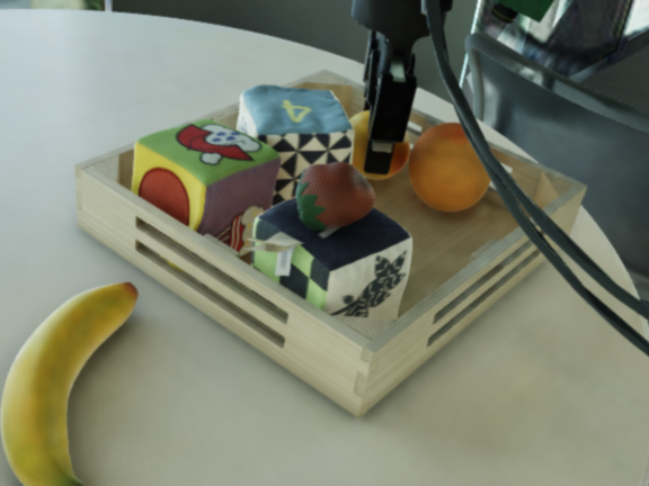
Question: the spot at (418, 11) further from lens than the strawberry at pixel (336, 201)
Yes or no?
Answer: yes

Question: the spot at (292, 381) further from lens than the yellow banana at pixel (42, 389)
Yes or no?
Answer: yes

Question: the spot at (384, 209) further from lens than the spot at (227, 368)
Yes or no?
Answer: yes

